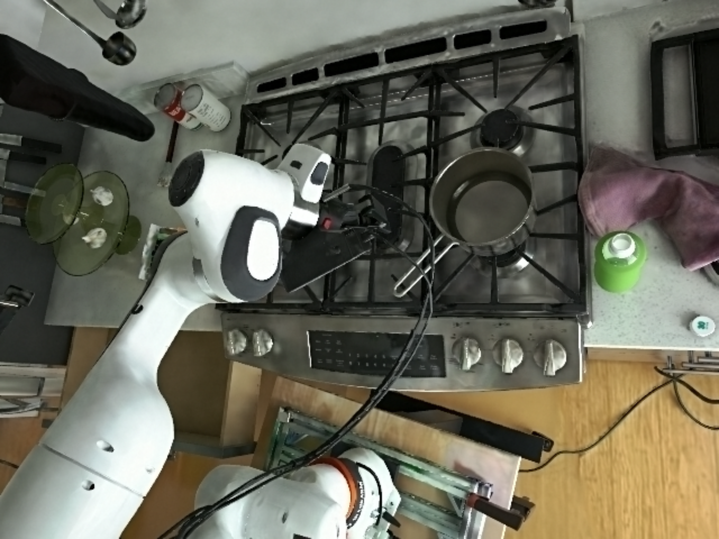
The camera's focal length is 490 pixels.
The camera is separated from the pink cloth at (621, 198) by 32.1 inches.
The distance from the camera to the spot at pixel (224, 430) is 46.5 inches.
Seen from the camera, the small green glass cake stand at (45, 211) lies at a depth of 47.7 inches.
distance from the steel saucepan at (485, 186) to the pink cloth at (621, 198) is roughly 8.8 inches
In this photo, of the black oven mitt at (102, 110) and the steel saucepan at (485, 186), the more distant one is the steel saucepan.
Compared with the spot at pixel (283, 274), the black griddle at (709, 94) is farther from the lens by 5.1 inches.
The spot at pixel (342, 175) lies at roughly 42.8 inches from the camera.
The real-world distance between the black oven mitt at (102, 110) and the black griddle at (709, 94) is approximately 39.1 inches.
